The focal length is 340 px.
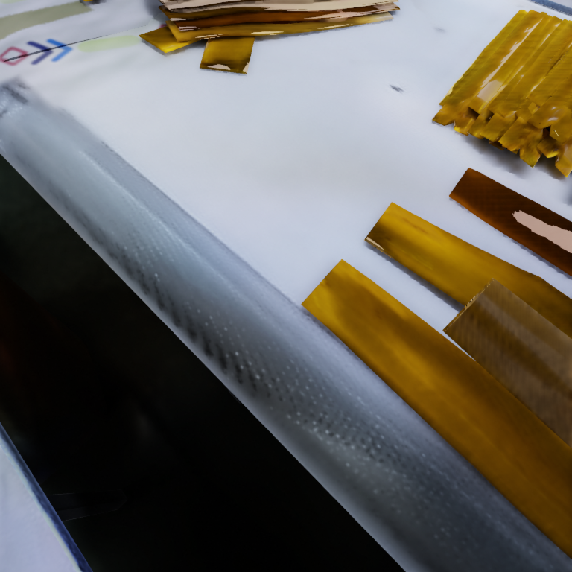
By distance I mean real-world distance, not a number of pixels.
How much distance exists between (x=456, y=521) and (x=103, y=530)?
85.1 cm

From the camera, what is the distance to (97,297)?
967 millimetres

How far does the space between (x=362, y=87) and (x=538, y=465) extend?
0.799 ft

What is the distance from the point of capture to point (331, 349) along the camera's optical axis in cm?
14.3

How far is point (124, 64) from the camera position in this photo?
0.787ft

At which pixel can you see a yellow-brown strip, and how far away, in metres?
(508,319), 0.093 metres

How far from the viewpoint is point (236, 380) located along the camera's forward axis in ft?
0.496

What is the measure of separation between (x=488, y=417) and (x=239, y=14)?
0.318 meters

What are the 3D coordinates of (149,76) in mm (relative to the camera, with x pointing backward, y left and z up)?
(-234, 95, 146)

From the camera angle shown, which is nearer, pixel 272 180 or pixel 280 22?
pixel 272 180

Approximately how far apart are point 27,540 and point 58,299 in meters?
0.757

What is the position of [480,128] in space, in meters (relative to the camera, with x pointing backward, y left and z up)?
(-0.218, -0.125, 0.102)

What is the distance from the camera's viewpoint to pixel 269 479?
2.521 ft

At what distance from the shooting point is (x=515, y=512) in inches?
4.63

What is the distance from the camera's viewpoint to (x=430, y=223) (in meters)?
0.182

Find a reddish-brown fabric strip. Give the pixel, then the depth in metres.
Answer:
[486,202], 0.190 metres

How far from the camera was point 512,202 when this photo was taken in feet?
0.620

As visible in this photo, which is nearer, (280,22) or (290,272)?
(290,272)
